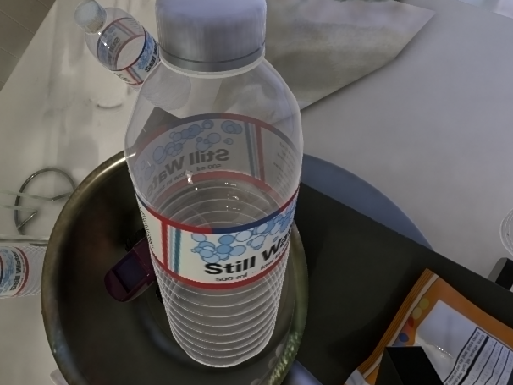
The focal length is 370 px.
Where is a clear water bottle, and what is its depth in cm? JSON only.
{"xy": [206, 128], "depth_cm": 10.1}
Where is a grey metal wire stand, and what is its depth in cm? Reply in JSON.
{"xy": [0, 238], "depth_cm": 47.0}
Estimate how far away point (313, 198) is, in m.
0.257
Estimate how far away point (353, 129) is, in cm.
45.9
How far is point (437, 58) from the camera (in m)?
0.441
